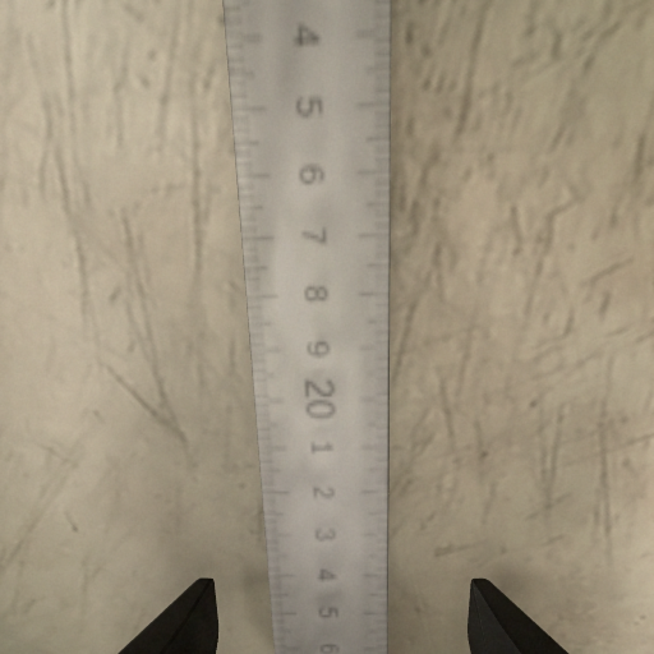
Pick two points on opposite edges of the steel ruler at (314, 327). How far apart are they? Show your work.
Actual span ≈ 2.5 cm
Edges: (249, 327), (389, 327)
Apparent span = 389 − 249 = 140 px
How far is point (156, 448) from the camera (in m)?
0.10
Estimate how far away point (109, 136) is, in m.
0.08
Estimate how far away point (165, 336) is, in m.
0.09
